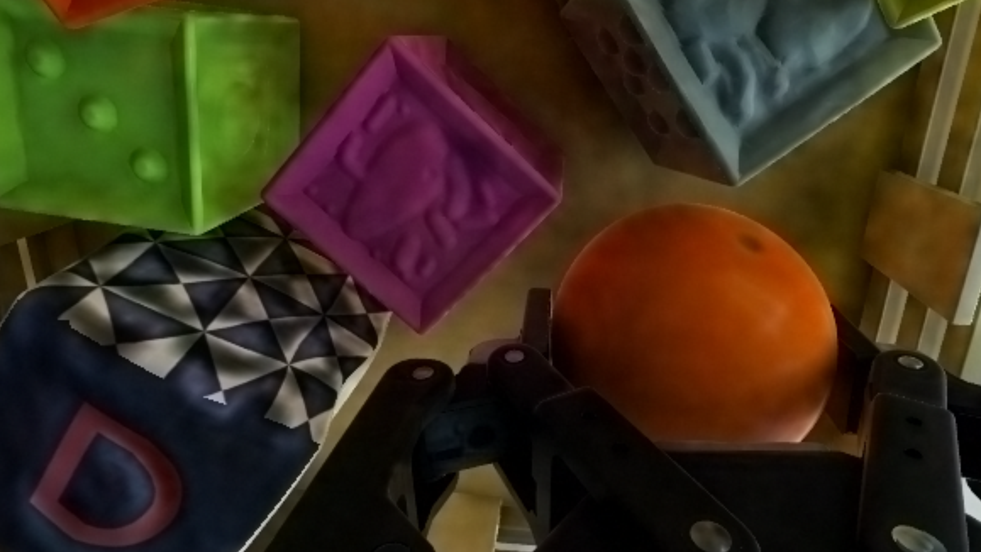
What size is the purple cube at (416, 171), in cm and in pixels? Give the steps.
Physical size ~ 5.4 cm
Edges: (334, 101), (509, 252)
Size in pixels = sqrt((509 - 334)**2 + (252 - 101)**2) = 231 px
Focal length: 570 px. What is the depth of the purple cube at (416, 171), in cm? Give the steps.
Distance = focal length * physical size / size in pixels = 570 * 5.4 / 231 = 13.3 cm
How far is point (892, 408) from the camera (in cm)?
9.6
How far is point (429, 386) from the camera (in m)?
0.11
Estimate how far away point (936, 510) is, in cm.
7.5
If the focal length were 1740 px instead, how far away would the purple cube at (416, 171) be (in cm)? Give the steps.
Distance = focal length * physical size / size in pixels = 1740 * 5.4 / 231 = 40.7 cm
